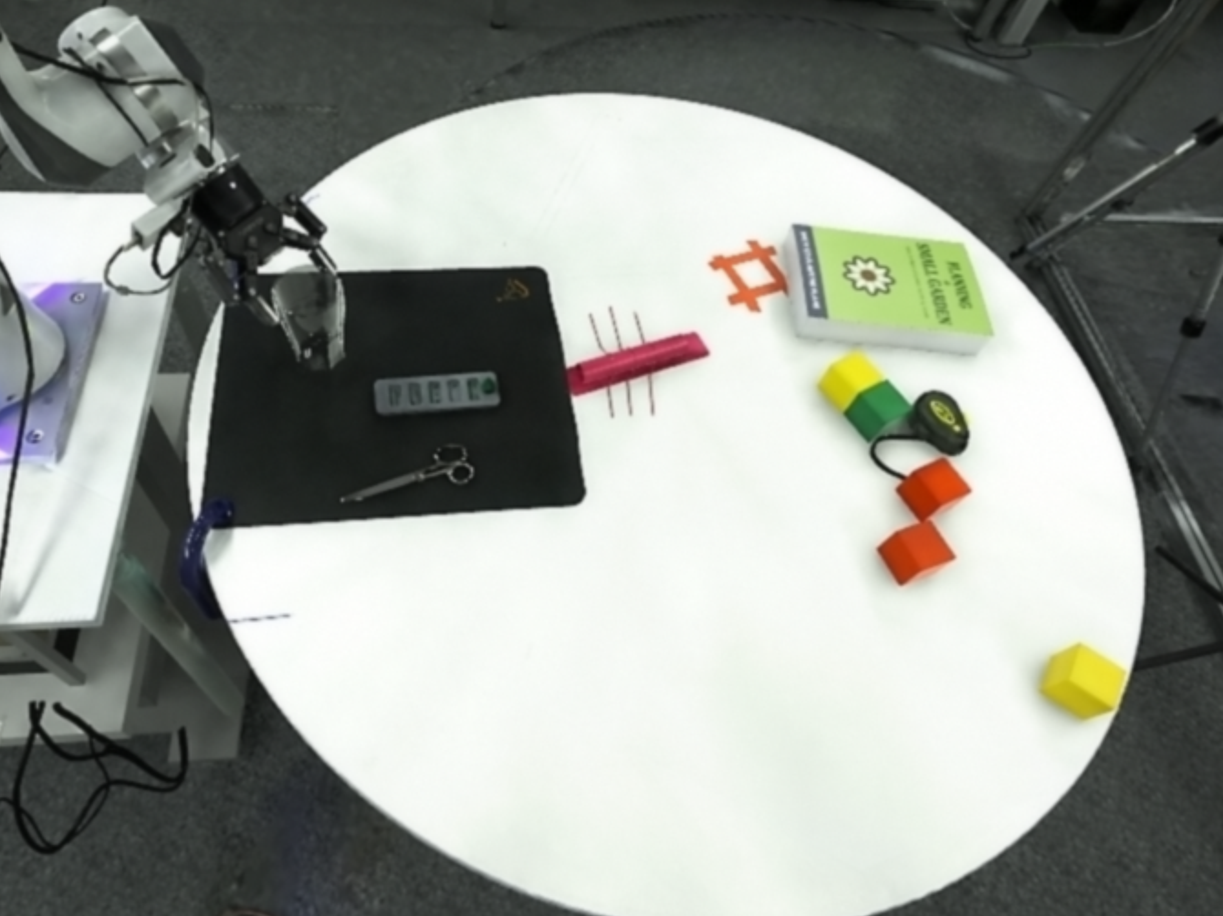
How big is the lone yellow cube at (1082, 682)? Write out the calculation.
Physical size ~ 6.7 cm
Endpoints: (1066, 709), (1100, 655)
Size in the image = sqrt((1100 - 1066)**2 + (709 - 655)**2) = 64 px
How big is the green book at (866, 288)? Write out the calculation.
Physical size ~ 26.4 cm
Endpoints: (788, 280), (983, 300)
Size in the image = sqrt((983 - 788)**2 + (300 - 280)**2) = 196 px
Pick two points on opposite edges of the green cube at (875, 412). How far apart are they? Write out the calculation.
Physical size ~ 6.8 cm
Endpoints: (856, 430), (897, 392)
Size in the image = sqrt((897 - 856)**2 + (430 - 392)**2) = 56 px
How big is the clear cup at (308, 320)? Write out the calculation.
Physical size ~ 12.7 cm
Endpoints: (308, 265), (308, 368)
Size in the image = 368 - 265 = 103 px
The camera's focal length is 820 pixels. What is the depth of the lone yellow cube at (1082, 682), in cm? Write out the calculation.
Distance = focal length * physical size / size in the image = 820 * 6.7 / 64 = 85.8 cm
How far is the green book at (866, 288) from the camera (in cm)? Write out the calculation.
Distance = focal length * physical size / size in the image = 820 * 26.4 / 196 = 110.4 cm
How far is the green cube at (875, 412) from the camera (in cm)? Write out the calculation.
Distance = focal length * physical size / size in the image = 820 * 6.8 / 56 = 99.6 cm
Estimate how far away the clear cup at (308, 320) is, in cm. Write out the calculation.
Distance = focal length * physical size / size in the image = 820 * 12.7 / 103 = 101.1 cm
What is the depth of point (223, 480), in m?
0.917
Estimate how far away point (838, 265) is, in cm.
113.9
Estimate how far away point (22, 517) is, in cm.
84.8
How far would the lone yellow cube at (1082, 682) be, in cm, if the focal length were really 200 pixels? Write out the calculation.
Distance = focal length * physical size / size in the image = 200 * 6.7 / 64 = 20.9 cm
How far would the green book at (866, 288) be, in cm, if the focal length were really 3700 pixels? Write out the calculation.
Distance = focal length * physical size / size in the image = 3700 * 26.4 / 196 = 498.4 cm
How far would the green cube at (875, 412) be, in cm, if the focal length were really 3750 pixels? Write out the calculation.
Distance = focal length * physical size / size in the image = 3750 * 6.8 / 56 = 455.4 cm
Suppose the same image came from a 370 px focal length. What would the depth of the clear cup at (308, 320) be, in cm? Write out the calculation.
Distance = focal length * physical size / size in the image = 370 * 12.7 / 103 = 45.6 cm
